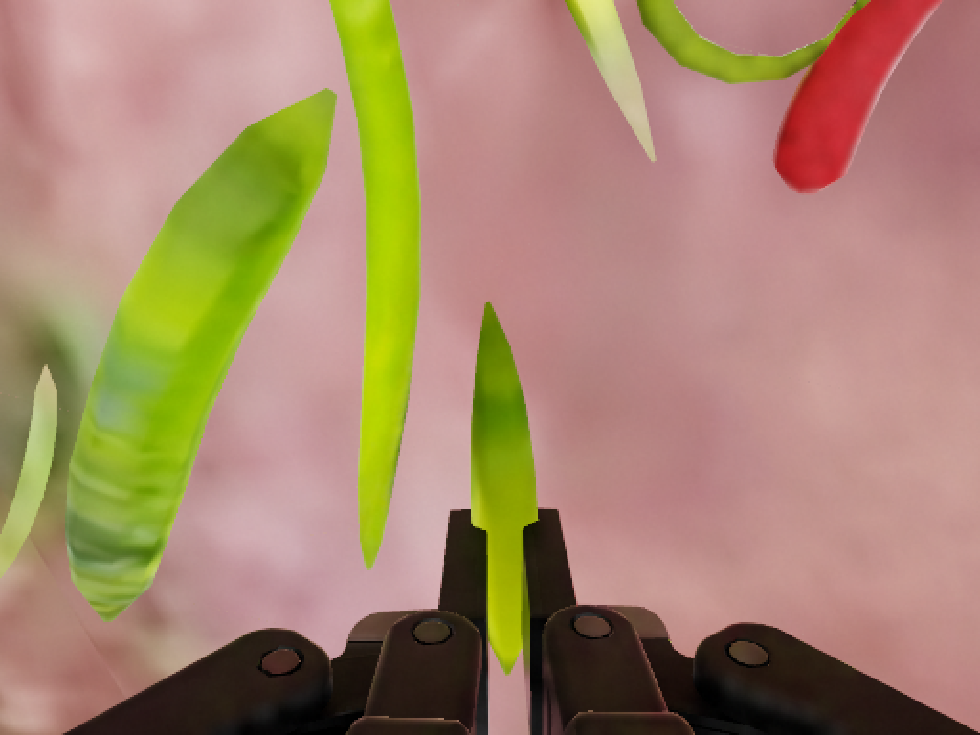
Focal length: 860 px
Q: How should I move — left/right, up/down — so the gripper aims at the small red pepper at [864, 43] in inches?
A: 3.0 inches to the right / 3.7 inches up
Q: What movement along the gripper's own three axes takes its tips to the curled green pepper at [743, 67] in inches?
A: 2.1 inches to the right / 3.5 inches up / 2.5 inches forward
Q: How far does the hand have to reach forward to get level with the small red pepper at [864, 43] in inches?
A: 2.2 inches
